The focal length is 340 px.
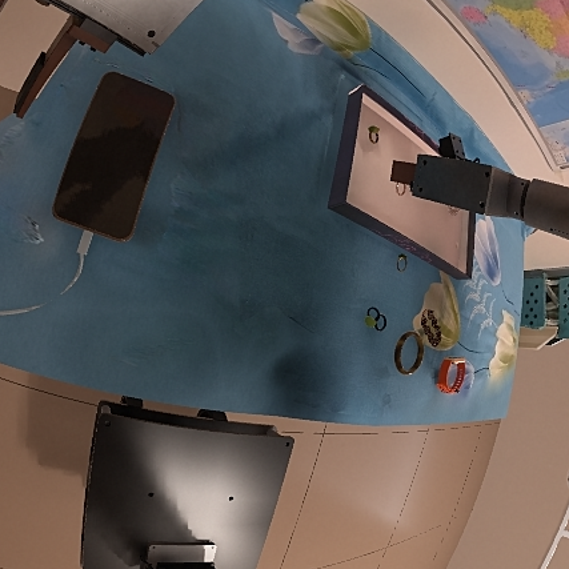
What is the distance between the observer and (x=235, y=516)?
2.310 ft

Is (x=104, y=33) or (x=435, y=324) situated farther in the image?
(x=435, y=324)

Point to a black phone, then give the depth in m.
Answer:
(88, 180), 0.249 m

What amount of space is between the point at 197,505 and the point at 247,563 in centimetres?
27.6

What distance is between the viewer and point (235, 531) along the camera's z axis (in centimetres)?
70.2

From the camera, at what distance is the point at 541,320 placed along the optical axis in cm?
103.5

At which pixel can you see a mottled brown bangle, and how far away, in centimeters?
(397, 345), 44.7 centimeters

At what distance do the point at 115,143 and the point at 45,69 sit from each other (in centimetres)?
13.3

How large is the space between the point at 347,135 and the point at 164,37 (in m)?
0.297

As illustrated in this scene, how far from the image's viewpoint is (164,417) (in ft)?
2.359

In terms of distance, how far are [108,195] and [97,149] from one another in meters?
0.044

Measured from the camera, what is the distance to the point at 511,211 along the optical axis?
0.913ft

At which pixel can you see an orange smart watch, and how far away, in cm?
(459, 360), 50.6 cm

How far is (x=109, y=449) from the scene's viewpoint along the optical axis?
57.0 centimetres

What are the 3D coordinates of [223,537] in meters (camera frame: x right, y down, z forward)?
(-0.143, 0.638, 0.684)

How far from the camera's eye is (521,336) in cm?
113.5

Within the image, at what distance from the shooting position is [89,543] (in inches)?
20.40

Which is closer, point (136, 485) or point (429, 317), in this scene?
point (429, 317)

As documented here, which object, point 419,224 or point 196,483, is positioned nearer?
point 419,224

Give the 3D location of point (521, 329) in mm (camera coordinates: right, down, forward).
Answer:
(958, 192, 1142)
